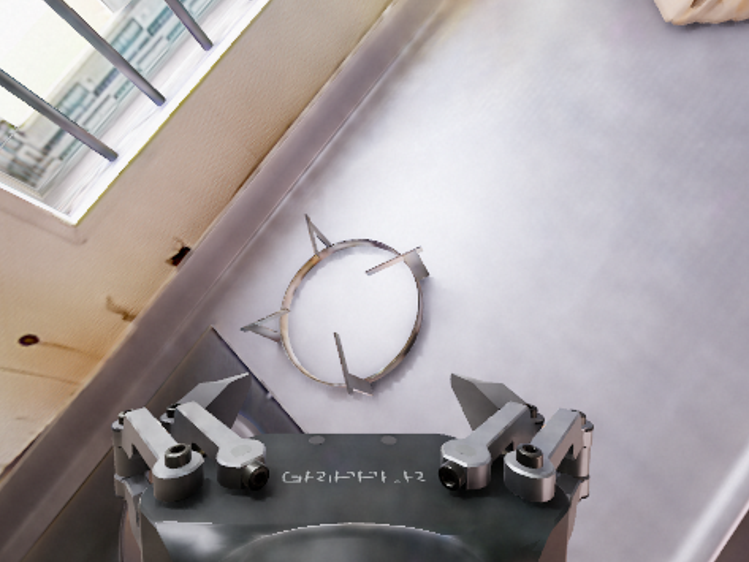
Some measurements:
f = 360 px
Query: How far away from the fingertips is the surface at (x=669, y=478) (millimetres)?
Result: About 274 mm
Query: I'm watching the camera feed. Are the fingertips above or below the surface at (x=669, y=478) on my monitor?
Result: Above
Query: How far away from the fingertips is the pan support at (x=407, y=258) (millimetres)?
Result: About 198 mm
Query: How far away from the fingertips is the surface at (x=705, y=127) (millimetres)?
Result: About 438 mm
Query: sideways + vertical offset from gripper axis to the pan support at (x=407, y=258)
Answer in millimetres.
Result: 60 mm right, 55 mm up
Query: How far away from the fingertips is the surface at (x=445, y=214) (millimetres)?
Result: About 301 mm
